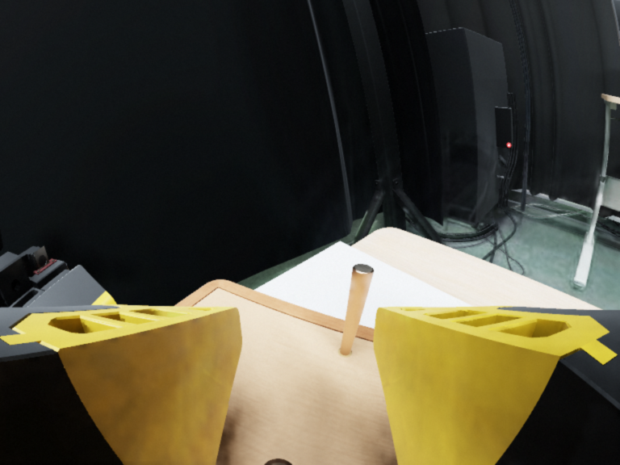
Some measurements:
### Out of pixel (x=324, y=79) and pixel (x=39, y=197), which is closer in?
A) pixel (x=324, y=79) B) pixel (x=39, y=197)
B

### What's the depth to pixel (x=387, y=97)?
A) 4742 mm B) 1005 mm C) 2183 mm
B

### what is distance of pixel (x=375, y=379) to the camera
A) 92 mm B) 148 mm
A

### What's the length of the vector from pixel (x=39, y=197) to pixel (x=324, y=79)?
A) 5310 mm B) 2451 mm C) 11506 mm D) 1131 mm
D

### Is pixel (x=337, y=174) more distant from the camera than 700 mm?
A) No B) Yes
B

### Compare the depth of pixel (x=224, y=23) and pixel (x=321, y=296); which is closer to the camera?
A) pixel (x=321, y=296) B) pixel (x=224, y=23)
A

